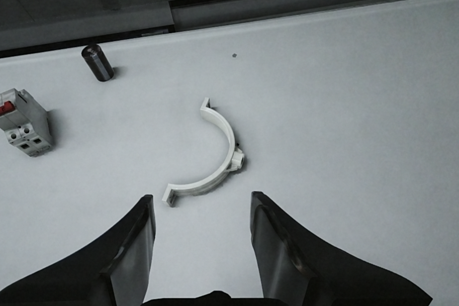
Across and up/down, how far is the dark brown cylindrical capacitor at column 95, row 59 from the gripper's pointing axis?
14.8 cm to the left, 4.5 cm up
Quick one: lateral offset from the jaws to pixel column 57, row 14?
21.5 cm to the left
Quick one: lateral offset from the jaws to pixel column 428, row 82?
29.6 cm to the right
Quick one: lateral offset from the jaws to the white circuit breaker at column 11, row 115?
22.8 cm to the left
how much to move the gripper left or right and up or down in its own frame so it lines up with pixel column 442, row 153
27.0 cm to the right, 4.2 cm down
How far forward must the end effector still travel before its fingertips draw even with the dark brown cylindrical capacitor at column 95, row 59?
31.0 cm
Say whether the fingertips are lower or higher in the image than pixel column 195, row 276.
higher
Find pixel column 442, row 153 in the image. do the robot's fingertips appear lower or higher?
lower
